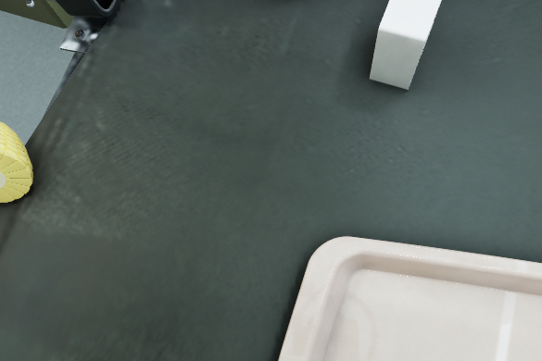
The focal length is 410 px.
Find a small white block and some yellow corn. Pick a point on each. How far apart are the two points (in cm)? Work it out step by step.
Small white block: pixel (403, 39), depth ≈ 18.2 cm
Yellow corn: pixel (6, 163), depth ≈ 19.8 cm
Offset in the image plane ≈ 19.2 cm
Depth offset = 19.8 - 18.2 = 1.6 cm
Straight-line distance = √(offset in the image plane² + depth offset²) = √(19.2² + 1.6²) = 19.3 cm
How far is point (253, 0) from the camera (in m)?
0.238
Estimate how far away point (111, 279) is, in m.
0.204
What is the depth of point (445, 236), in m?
0.193
